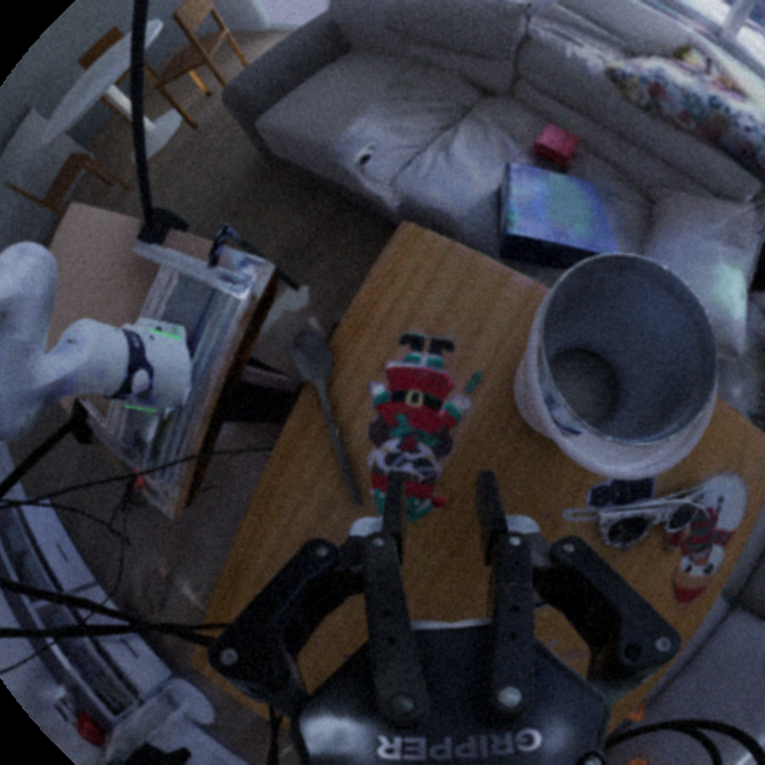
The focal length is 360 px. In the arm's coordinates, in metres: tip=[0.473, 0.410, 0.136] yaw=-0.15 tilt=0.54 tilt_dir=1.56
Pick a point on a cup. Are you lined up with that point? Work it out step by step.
Cup: at (620, 389)
Spot straight below the gripper: (448, 455)
Offset right in the picture ≈ 0.136 m
Offset up in the picture ≈ 0.052 m
Picture right, in the arm's axes = (cos(yaw), sin(yaw)) = (cos(-0.15), sin(-0.15)) = (0.989, -0.149)
Picture up, in the arm's axes = (-sin(yaw), cos(yaw)) = (0.149, 0.989)
Move = offset right × picture right + offset up × picture up = 0.136 × (0.989, -0.149) + 0.052 × (0.149, 0.989) = (0.142, 0.031) m
Target = tip + move = (0.473, 0.410) + (0.142, 0.031) = (0.615, 0.441) m
Length of the move = √(0.142² + 0.031²) = 0.145 m
Lined up (within 0.02 m)? 0.145 ≥ 0.02, so no
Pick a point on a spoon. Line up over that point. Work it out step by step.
Spoon: at (311, 351)
Spot straight below the gripper: (448, 455)
Offset right in the picture ≈ -0.123 m
Offset up in the picture ≈ 0.091 m
Picture right, in the arm's axes = (cos(yaw), sin(yaw)) = (cos(-0.15), sin(-0.15)) = (0.989, -0.149)
Picture up, in the arm's axes = (-sin(yaw), cos(yaw)) = (0.149, 0.989)
Move = offset right × picture right + offset up × picture up = -0.123 × (0.989, -0.149) + 0.091 × (0.149, 0.989) = (-0.108, 0.108) m
Target = tip + move = (0.473, 0.410) + (-0.108, 0.108) = (0.365, 0.518) m
Length of the move = √((-0.108)² + 0.108²) = 0.153 m
Lined up before moving (within 0.02 m)? 0.153 ≥ 0.02, so no
